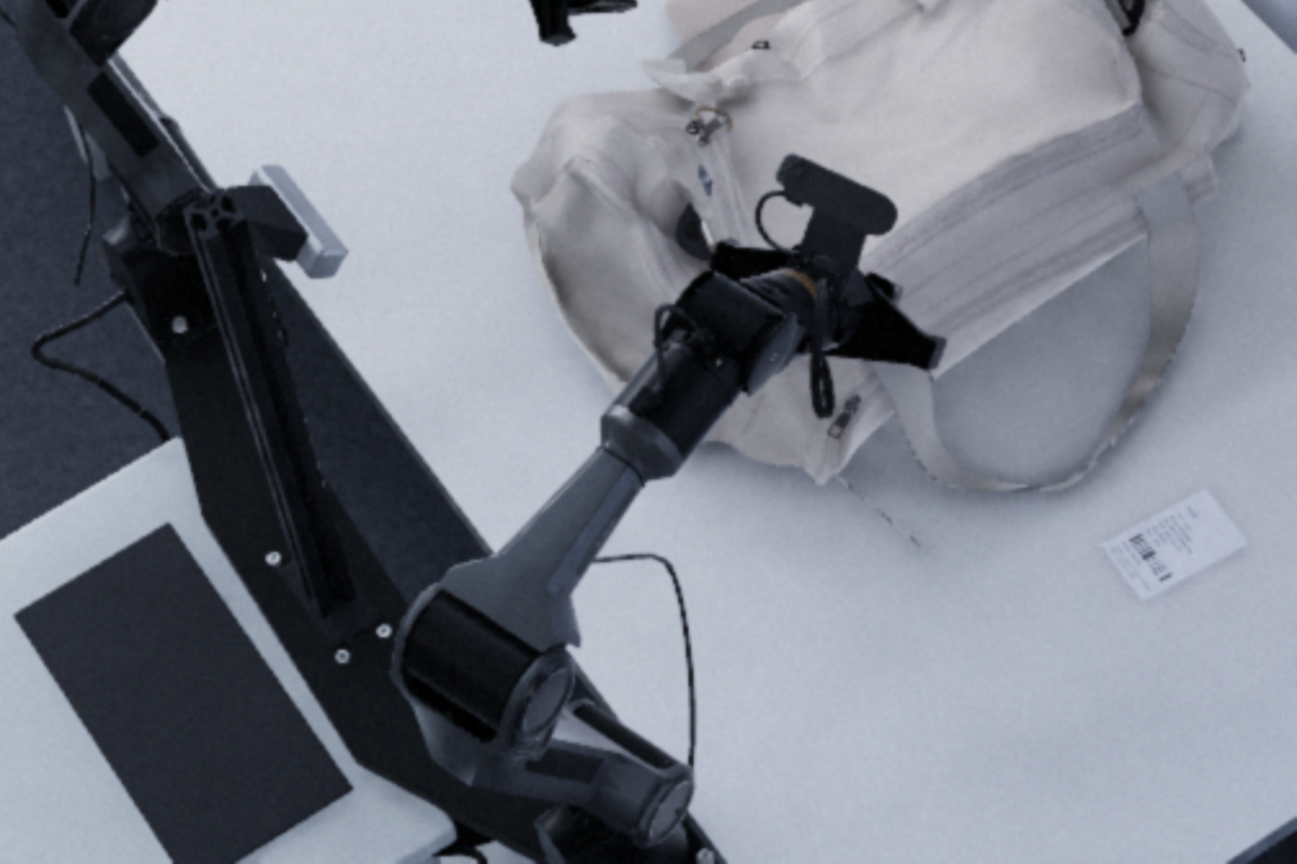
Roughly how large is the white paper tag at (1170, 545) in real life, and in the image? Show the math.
True span ≈ 8.9 cm
Endpoints: (1121, 573), (1227, 515)
Span in the image = √((1227 - 1121)² + (573 - 515)²) = 121 px
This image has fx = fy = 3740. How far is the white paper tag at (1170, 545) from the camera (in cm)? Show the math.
Distance from the camera = focal length · true span / span in the image = 3740 · 8.9 / 121 = 275.1 cm
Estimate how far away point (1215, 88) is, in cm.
271.0
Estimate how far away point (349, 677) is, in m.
2.685
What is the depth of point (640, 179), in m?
2.688
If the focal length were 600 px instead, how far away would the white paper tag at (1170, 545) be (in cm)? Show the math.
Distance from the camera = focal length · true span / span in the image = 600 · 8.9 / 121 = 44.1 cm
